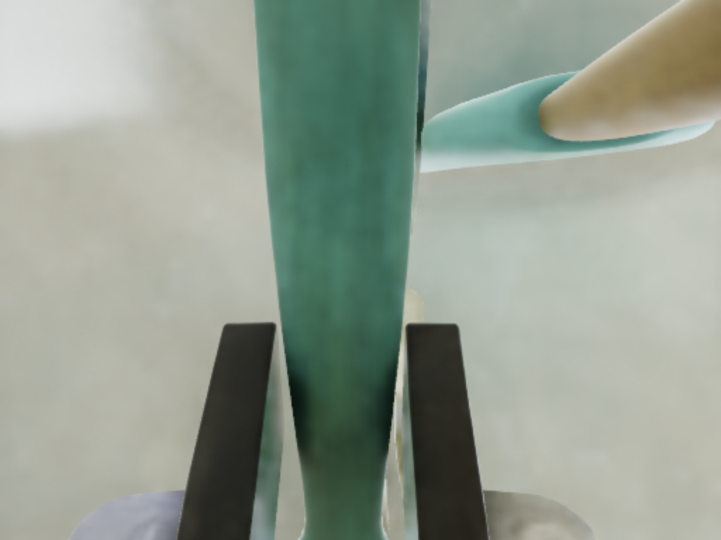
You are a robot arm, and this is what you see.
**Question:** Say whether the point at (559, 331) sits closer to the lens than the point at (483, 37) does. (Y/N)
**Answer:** N

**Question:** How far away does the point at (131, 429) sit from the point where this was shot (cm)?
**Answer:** 17.6 cm

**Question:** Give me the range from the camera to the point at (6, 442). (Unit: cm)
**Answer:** 15.4 cm

